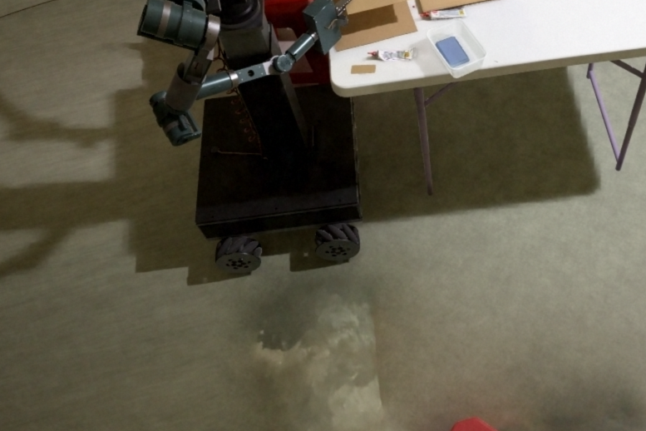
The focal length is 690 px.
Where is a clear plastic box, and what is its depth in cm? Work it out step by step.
Pixel: (476, 61)
Opposite edges: (440, 59), (474, 34)
Size in pixels = √((474 − 440)² + (59 − 34)²) = 42 px
Actual size ≈ 12.1 cm
Distance = focal length × actual size / size in pixels = 690 × 12.1 / 42 = 198.8 cm
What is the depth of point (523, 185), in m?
2.639
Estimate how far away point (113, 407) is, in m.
2.298
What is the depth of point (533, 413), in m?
2.186
